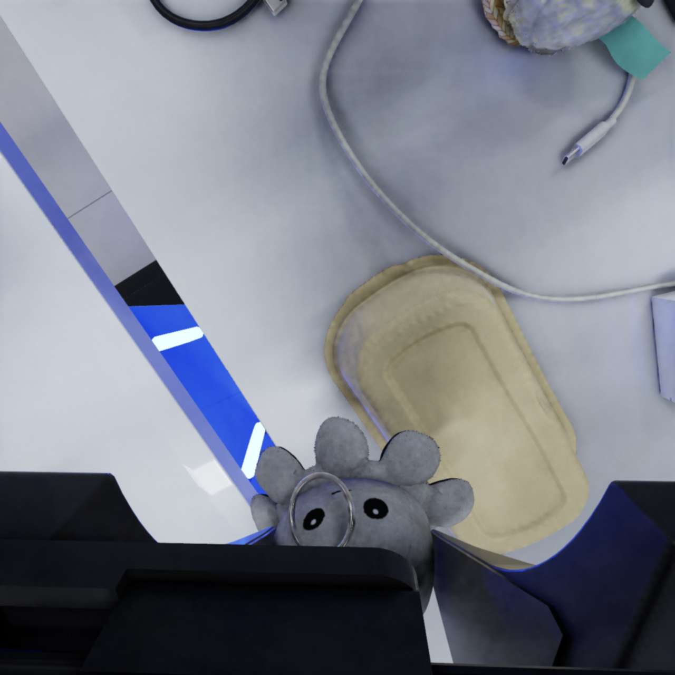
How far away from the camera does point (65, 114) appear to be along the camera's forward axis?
8.40 inches

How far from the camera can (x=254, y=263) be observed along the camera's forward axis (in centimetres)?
23.1

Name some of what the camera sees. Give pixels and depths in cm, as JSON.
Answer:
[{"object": "black cables", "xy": [250, 6], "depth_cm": 19.2}, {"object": "white cable", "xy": [456, 260], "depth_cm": 20.5}]

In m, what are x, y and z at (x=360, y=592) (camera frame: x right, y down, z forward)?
(0.002, 0.025, 0.037)

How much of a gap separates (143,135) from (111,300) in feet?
0.334

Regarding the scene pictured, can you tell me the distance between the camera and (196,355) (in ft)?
2.067

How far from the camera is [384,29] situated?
0.662 feet

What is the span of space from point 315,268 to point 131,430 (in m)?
0.164

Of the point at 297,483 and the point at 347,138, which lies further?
the point at 347,138

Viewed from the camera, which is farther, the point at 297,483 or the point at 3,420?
the point at 3,420

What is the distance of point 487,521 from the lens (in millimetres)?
214

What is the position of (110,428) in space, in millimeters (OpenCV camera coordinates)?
(-152, 61, 256)

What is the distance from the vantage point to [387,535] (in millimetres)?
120

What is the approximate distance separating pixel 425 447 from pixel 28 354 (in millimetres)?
252

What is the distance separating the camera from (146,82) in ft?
0.686

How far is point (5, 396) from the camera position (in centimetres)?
25.0

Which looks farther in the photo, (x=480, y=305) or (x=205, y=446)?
(x=205, y=446)

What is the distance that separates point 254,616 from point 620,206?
0.887 ft
